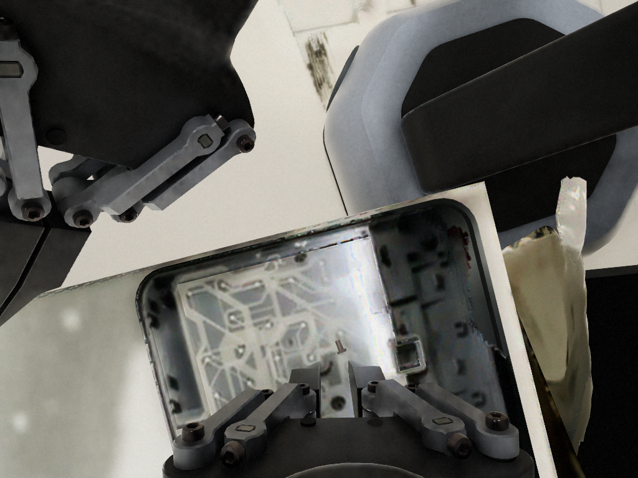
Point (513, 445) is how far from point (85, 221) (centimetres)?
14
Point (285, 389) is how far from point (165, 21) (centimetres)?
11
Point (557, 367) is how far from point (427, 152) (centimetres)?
38
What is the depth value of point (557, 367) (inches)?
12
